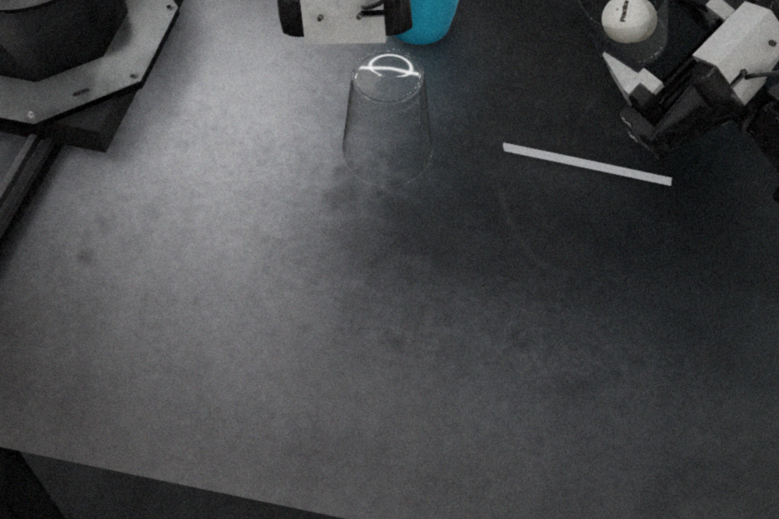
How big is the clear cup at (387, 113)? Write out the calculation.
Physical size ≈ 11.4 cm
Endpoints: (387, 48), (387, 186)
Size in pixels = 186 - 48 = 138 px
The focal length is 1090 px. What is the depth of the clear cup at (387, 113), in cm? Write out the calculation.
Depth = focal length · physical size / size in pixels = 1090 · 11.4 / 138 = 90.0 cm
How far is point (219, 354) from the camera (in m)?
0.786
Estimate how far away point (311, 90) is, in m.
0.940
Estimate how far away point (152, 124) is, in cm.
90.0
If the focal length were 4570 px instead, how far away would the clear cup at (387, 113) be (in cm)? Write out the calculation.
Depth = focal length · physical size / size in pixels = 4570 · 11.4 / 138 = 377.5 cm
